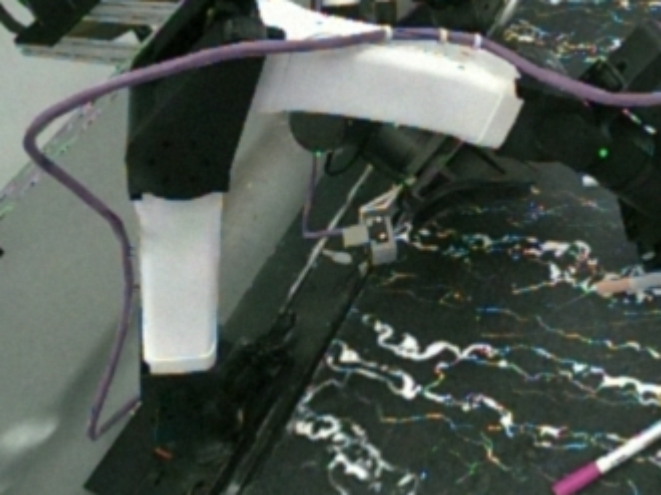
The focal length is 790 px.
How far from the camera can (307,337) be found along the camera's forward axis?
837 millimetres

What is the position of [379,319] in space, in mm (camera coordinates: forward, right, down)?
(816, 51, 73)

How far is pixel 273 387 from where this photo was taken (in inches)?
30.94

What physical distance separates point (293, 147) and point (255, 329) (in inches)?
10.96

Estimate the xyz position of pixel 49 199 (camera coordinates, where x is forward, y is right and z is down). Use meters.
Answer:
(1.132, -0.383, -0.068)

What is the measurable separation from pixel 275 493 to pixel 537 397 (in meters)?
0.249

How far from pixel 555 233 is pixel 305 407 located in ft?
1.008

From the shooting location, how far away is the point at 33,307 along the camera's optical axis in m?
1.002

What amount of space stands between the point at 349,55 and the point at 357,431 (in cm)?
39.2

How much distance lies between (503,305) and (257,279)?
11.19 inches

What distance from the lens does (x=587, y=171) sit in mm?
588

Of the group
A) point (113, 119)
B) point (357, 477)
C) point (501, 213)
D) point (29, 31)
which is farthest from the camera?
point (29, 31)

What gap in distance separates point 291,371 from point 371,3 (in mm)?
371

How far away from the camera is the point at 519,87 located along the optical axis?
50.3cm

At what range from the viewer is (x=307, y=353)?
0.824 m

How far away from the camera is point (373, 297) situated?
83.6 cm

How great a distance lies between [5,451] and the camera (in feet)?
2.868

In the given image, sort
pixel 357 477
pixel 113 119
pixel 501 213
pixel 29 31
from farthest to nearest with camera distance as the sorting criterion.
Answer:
pixel 29 31 > pixel 113 119 > pixel 501 213 > pixel 357 477

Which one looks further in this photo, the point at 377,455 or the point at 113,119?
the point at 113,119

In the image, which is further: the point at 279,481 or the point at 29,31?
the point at 29,31

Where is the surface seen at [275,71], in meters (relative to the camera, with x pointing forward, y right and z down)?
(0.467, -0.032, -0.104)

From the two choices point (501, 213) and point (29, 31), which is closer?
point (501, 213)

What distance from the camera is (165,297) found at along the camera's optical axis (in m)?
0.604
